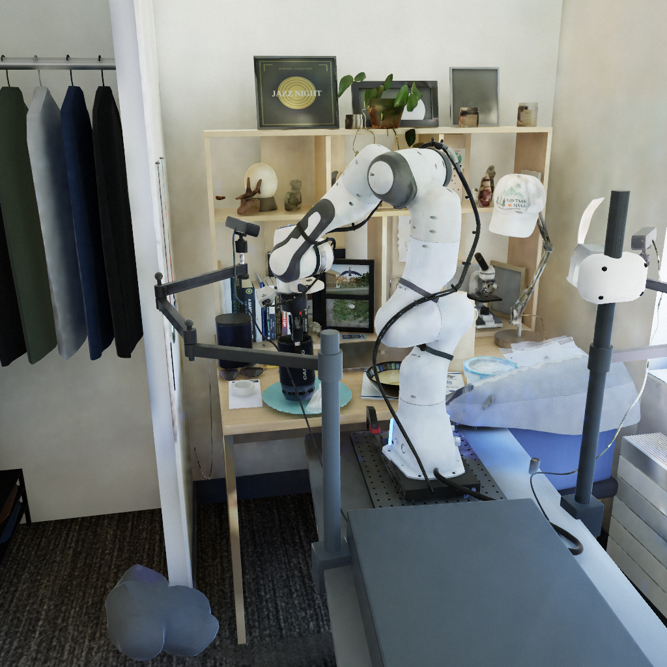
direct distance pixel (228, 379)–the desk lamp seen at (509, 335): 1.04 m
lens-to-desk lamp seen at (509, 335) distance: 2.45 m
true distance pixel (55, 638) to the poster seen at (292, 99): 1.90 m
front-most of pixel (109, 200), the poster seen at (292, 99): Pixel (109, 200)
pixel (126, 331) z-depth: 1.93 m
